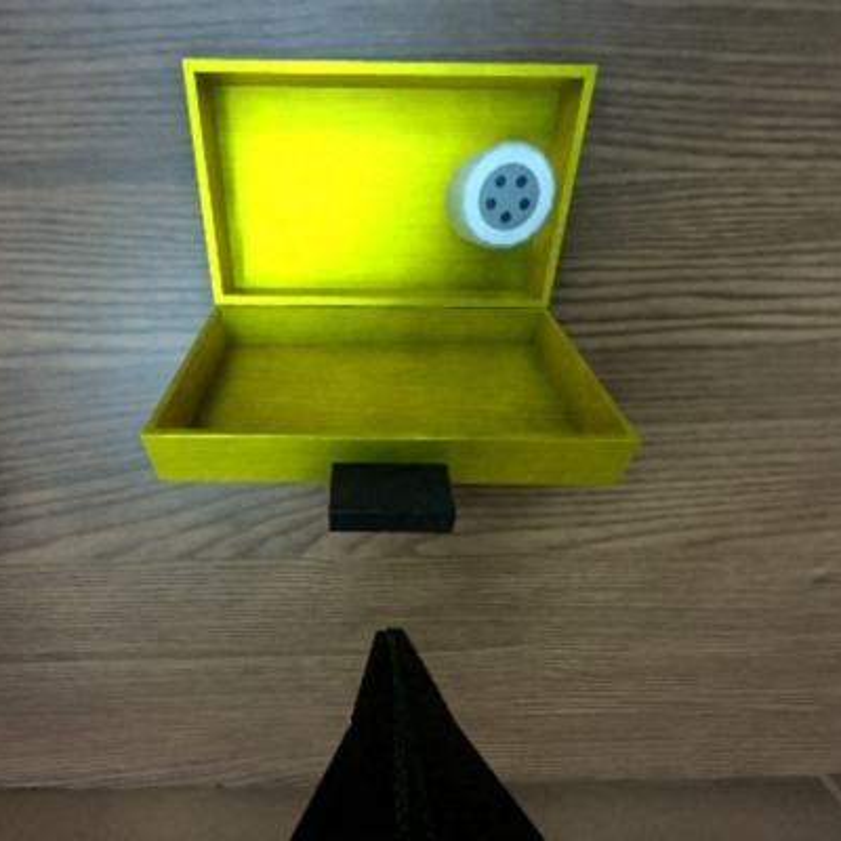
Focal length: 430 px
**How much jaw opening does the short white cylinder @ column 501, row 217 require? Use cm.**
3.6 centimeters

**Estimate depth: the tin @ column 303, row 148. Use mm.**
155 millimeters

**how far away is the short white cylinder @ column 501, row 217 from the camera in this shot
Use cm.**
13.8 centimeters

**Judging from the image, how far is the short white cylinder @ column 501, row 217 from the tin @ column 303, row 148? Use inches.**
2.9 inches

